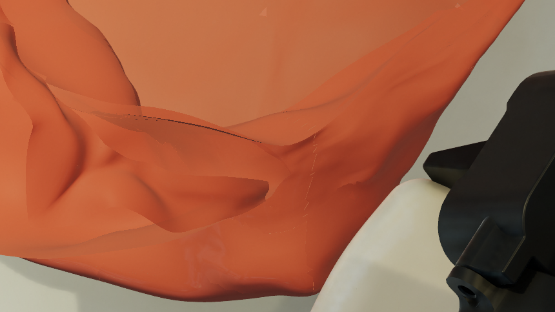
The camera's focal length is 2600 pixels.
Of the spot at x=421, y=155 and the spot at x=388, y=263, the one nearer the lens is the spot at x=388, y=263.
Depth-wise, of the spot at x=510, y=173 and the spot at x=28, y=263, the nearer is the spot at x=510, y=173.
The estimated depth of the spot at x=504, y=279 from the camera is 49.3cm.
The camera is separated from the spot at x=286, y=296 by 79.4cm.
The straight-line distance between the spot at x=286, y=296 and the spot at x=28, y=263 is 8.0cm.
